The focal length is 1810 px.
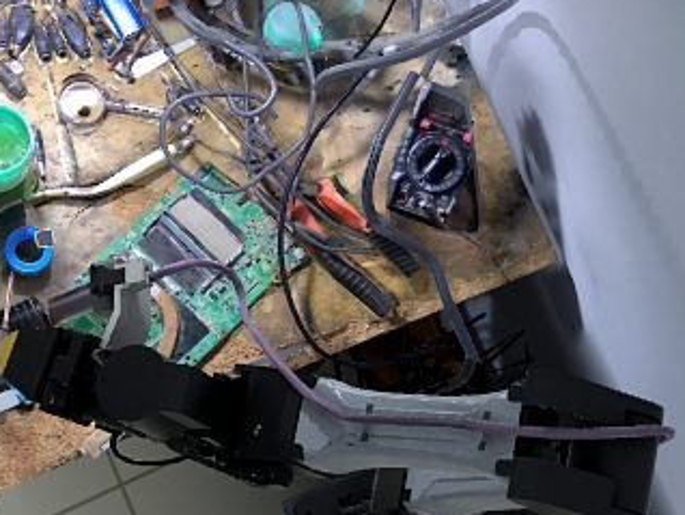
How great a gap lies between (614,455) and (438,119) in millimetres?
446

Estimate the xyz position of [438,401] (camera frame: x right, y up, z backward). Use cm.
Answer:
(6.6, -10.0, -125.0)

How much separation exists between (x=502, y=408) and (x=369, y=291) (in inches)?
16.36

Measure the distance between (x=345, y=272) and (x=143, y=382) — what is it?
1.219ft

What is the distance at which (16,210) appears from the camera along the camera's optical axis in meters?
1.590

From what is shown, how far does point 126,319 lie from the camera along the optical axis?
4.605 feet

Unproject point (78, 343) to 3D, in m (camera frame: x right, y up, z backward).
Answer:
(-0.197, -0.065, -1.367)

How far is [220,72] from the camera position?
1650 millimetres

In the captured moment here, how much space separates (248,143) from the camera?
1.634 meters

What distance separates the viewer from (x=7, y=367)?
1408 millimetres

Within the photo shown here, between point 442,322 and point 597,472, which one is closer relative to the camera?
point 597,472

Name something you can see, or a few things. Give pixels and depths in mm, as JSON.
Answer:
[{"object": "magnifying glass", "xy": [85, 110], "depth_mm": 1620}]

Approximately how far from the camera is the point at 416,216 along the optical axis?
5.295 ft

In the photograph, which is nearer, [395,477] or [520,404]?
[520,404]

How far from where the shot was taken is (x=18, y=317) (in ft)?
5.031

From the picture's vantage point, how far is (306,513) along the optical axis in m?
1.578

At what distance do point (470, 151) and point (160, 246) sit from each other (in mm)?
285

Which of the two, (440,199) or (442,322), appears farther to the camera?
(442,322)
